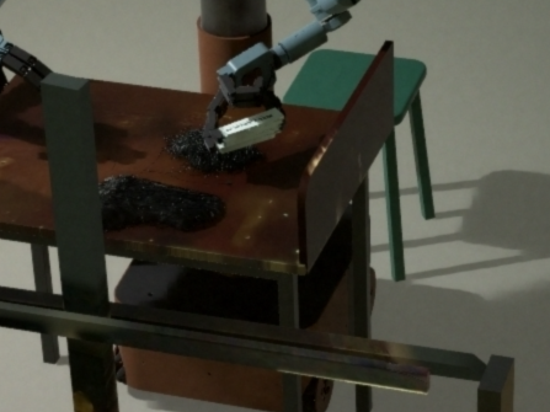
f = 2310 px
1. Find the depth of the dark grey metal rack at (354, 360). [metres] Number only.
3.83
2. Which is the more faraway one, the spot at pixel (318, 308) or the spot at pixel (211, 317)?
spot at pixel (318, 308)
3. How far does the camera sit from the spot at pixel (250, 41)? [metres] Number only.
4.75
